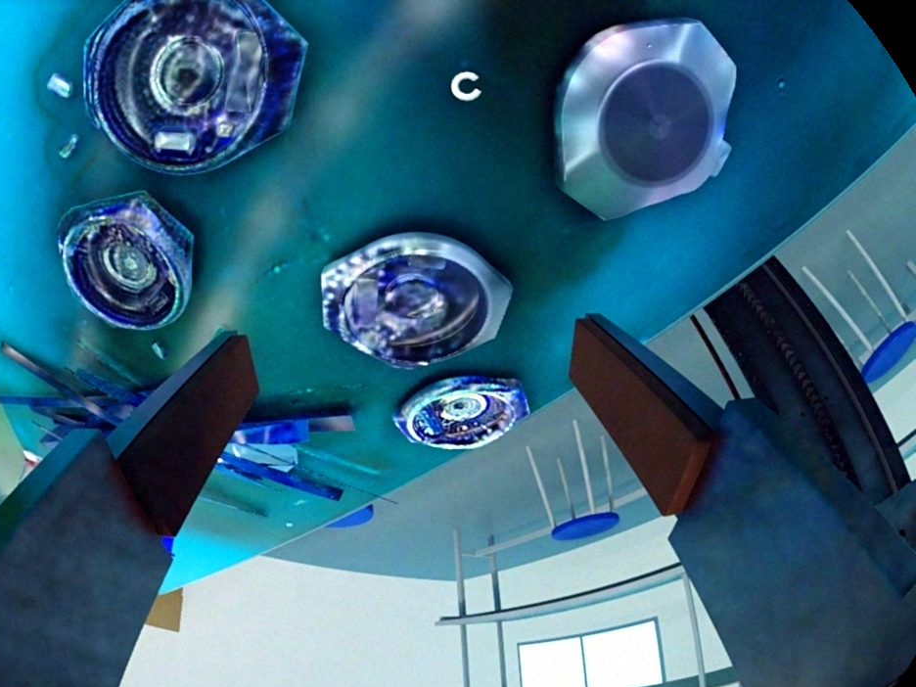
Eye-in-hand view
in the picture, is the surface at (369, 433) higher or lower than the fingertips lower
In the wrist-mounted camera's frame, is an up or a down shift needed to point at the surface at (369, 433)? down
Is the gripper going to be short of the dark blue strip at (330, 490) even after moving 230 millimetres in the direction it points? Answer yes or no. no
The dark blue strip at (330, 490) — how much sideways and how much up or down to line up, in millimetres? left by 50 millimetres / down by 135 millimetres
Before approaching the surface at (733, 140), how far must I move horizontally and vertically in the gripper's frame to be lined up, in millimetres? right by 92 millimetres / up by 62 millimetres
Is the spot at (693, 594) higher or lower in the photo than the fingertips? lower
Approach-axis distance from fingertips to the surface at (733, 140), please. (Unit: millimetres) 15 millimetres
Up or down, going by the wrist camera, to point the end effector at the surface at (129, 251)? up
